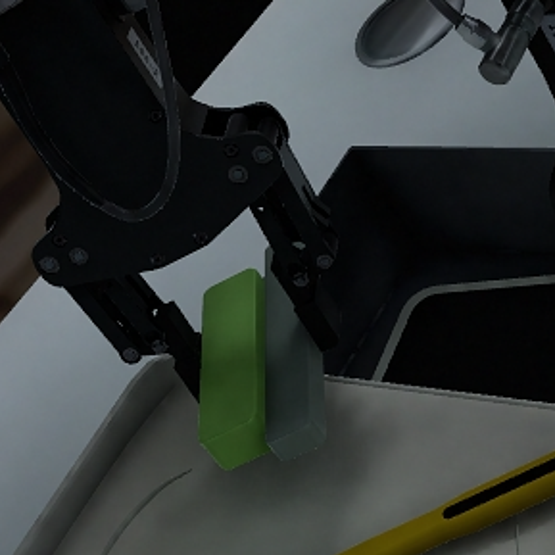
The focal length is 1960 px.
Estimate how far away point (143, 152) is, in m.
0.607
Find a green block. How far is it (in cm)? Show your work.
Position in the image: (265, 415)
Opposite edges: (201, 360), (322, 355)
Span in the image = sqrt((322 - 201)^2 + (360 - 355)^2) = 121 px
Actual span: about 4.2 cm
Depth = focal length * actual span / span in the image = 1960 * 4.2 / 121 = 68.0 cm
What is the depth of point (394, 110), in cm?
88.7
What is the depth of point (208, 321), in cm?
66.5
